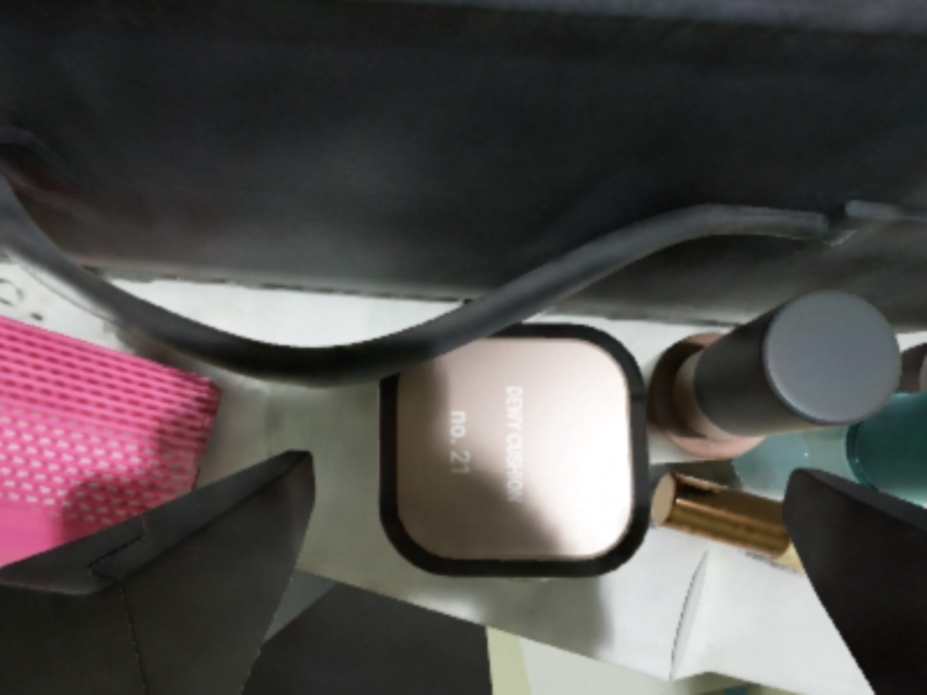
displacement to the square cushion compact at <534, 495>, fingertip origin, gripper axes
left: 0.0 cm, down: 1.3 cm, forward: 1.9 cm
which direction should the robot hand go, and how much, to face point <583, 100> straight on
right: 0.5 cm, up: 6.6 cm
Where does point <458, 452> sit, left or right, with respect to the gripper?
left
Are my finger tips less than 10 cm off from point <606, 49>? Answer yes or no.
yes
